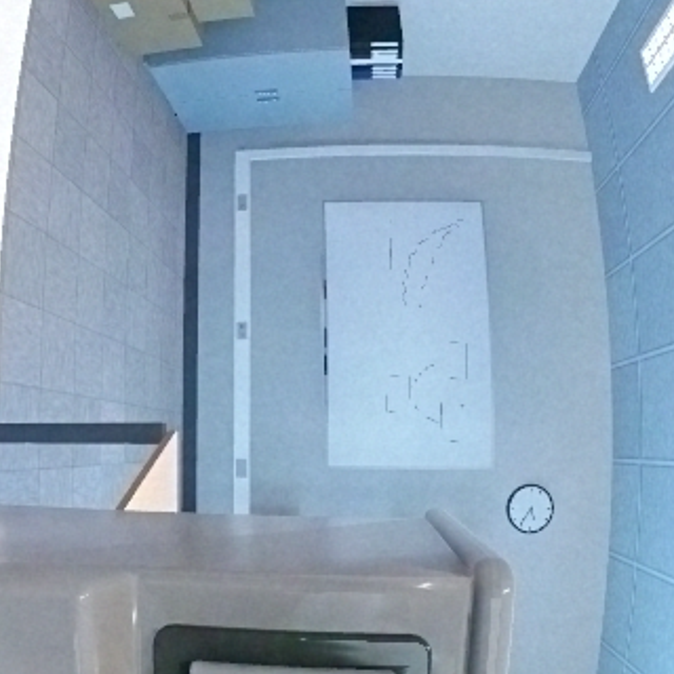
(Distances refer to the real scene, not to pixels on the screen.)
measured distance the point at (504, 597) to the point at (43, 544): 134 millimeters
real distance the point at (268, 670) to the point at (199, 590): 27 millimeters
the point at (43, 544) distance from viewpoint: 176 millimeters
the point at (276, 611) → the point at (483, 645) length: 51 millimeters
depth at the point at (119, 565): 151 millimeters
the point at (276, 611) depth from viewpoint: 148 millimeters
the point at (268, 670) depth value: 139 millimeters
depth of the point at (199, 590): 149 millimeters
